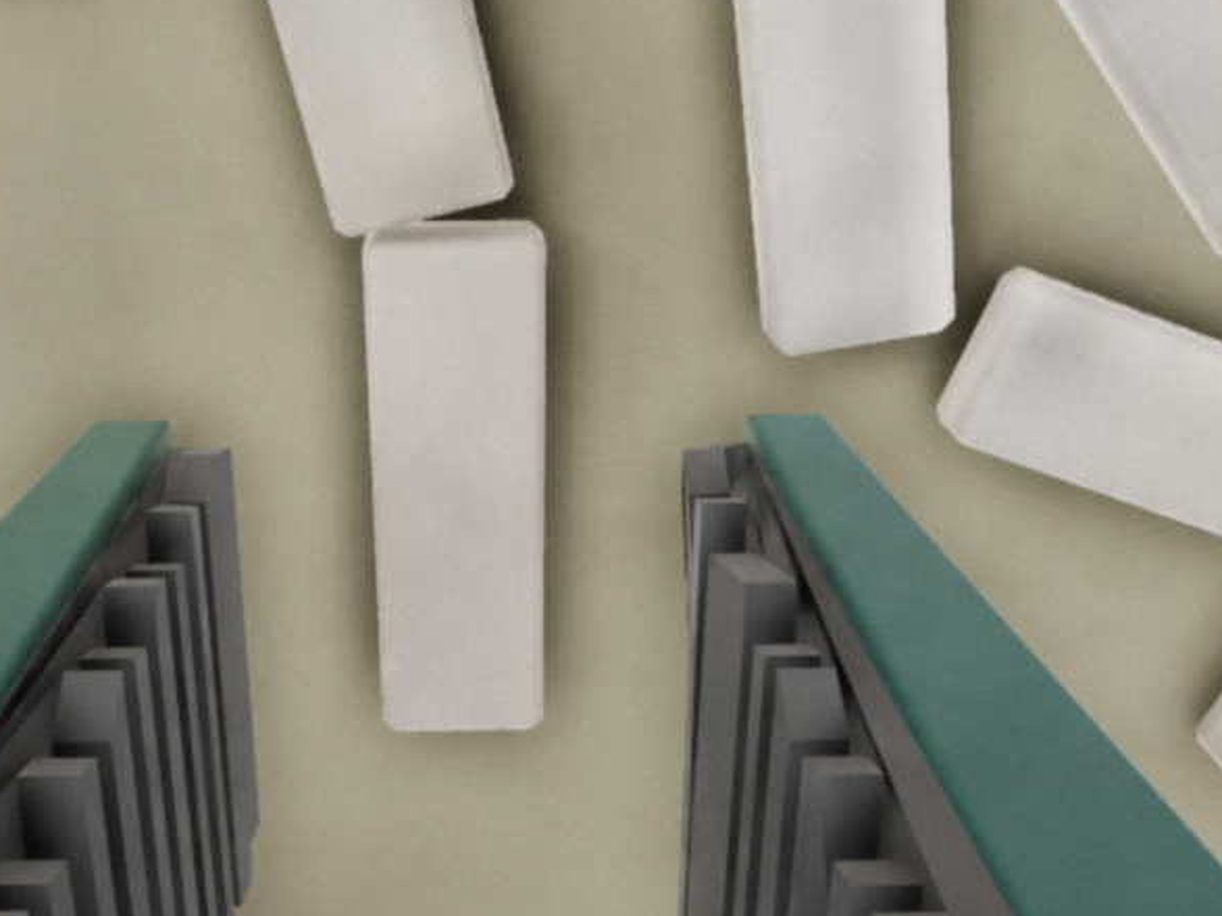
Input: How long would the small white block located at (452, 367) be if I held it up to a ruler? Give it in metres.
Output: 0.032 metres
Input: width of the small white block located at (452, 367)? Give it in metres.
Output: 0.010 metres
